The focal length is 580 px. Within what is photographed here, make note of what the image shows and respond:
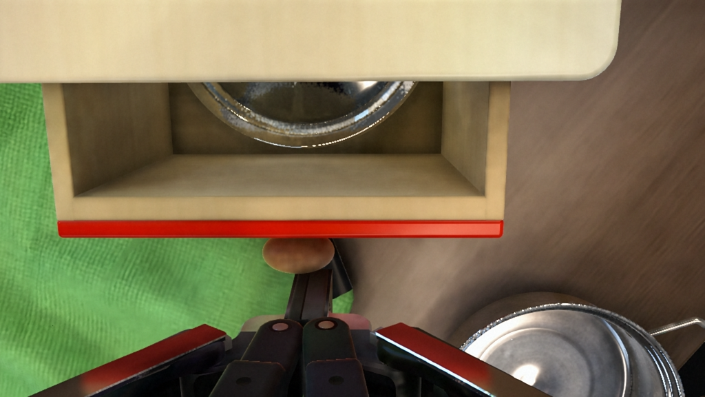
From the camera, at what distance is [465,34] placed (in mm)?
118

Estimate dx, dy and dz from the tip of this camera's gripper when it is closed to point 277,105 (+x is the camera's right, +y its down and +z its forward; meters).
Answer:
(-0.016, -0.067, 0.023)

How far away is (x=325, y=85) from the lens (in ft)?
0.694

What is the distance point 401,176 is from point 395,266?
3.20 inches

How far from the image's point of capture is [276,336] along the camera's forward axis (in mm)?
140

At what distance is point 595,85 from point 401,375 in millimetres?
151

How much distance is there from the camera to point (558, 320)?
24.6 centimetres

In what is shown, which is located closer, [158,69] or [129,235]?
[158,69]

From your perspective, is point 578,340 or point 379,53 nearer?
point 379,53

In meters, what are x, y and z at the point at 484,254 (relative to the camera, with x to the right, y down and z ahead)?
(0.055, 0.024, 0.241)

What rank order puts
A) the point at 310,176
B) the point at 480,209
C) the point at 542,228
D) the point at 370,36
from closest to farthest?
1. the point at 370,36
2. the point at 480,209
3. the point at 310,176
4. the point at 542,228

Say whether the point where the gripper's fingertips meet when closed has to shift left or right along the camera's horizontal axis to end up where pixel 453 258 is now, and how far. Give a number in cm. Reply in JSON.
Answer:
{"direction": "right", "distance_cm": 5.5}

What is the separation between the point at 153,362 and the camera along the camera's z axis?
0.421 ft

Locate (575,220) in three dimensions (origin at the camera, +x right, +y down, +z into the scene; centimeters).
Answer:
(9.2, 0.9, 23.8)

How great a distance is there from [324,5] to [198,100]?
0.111m

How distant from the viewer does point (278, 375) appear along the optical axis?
0.120m

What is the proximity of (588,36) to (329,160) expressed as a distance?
4.05 inches

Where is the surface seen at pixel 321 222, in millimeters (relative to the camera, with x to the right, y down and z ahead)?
(-8, 6, 144)

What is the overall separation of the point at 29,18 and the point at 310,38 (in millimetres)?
58

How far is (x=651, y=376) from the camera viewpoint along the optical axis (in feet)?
0.766

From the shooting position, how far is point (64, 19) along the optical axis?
0.388 feet

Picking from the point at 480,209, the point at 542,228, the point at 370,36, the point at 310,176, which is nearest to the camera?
the point at 370,36

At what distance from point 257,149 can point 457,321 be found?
0.112m

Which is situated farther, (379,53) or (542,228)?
(542,228)

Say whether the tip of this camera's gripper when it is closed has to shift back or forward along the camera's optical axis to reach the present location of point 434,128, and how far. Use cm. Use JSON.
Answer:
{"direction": "forward", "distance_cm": 2.5}

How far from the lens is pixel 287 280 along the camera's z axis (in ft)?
0.761

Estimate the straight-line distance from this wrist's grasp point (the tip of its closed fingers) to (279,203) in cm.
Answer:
5.8
